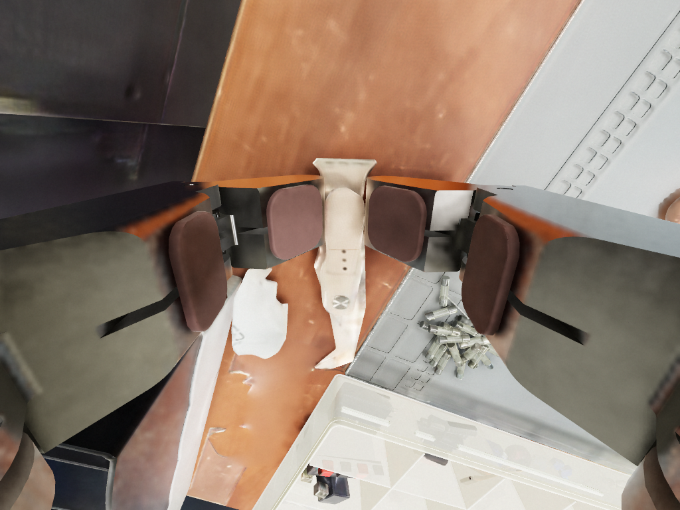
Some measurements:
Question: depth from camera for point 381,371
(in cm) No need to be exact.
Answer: 20 cm

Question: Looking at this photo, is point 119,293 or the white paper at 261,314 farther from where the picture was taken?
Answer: The white paper at 261,314

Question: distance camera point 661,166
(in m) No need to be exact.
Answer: 0.14 m

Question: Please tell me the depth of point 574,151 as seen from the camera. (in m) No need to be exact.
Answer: 0.14 m

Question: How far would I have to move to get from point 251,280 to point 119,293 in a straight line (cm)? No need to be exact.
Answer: 11 cm

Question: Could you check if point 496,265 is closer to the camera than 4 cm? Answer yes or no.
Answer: No

